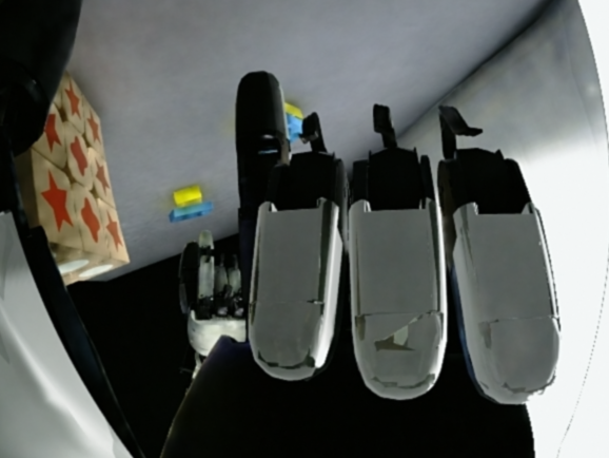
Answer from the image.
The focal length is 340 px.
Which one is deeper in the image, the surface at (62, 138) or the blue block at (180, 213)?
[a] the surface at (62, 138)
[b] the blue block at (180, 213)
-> b
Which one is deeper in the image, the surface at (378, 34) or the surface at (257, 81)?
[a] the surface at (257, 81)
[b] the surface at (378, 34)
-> b
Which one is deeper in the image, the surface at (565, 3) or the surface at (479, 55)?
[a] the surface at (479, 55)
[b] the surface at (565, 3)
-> a
